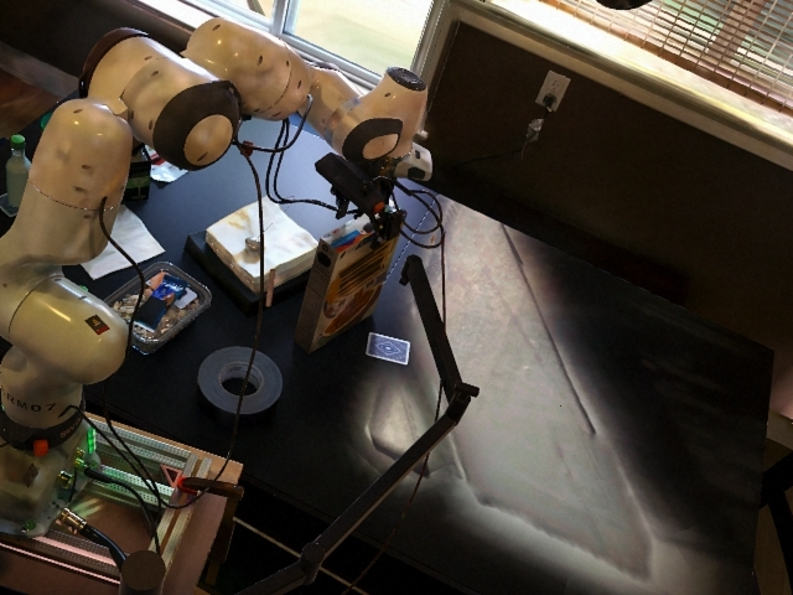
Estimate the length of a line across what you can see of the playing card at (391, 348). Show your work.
Real size ≈ 8.7 cm
Edges: (368, 343), (408, 353)
Size in pixels = √((408 - 368)² + (353 - 343)²) = 41 px
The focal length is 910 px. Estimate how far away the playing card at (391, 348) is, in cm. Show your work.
Depth = focal length × real size / size in pixels = 910 × 8.7 / 41 = 193.1 cm
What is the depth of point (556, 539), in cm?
167.9
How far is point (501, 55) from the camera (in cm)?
255.6
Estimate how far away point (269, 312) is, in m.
1.863
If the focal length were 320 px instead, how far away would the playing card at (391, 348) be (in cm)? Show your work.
Depth = focal length × real size / size in pixels = 320 × 8.7 / 41 = 67.9 cm
